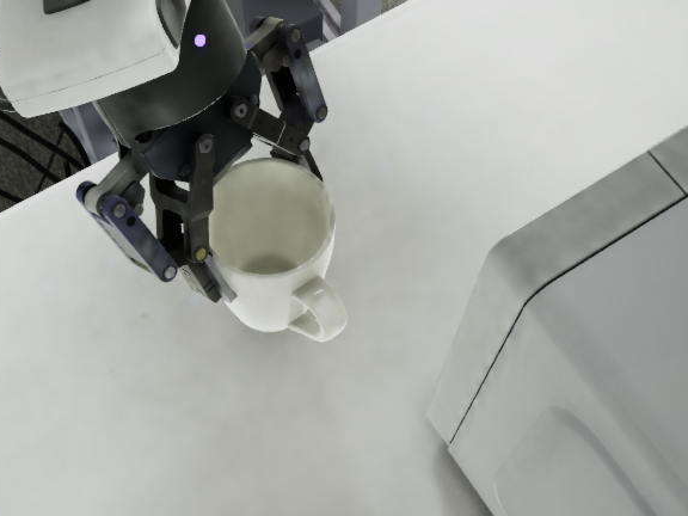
(1) how far is the white mug at (255,210) from point (100,331) in real life
Solution: 13.8 cm
(2) Depth of the white mug at (255,210) from the viewer?
Solution: 56.9 cm
(3) What's the distance to point (653,444) from the camera position?
Solution: 35.6 cm
(4) Which of point (167,301) or point (219,272) is the shorter distance from the camera?
Solution: Point (219,272)
(5) How far does point (253,484) lie from the point of view of this shot?
Solution: 59.3 cm
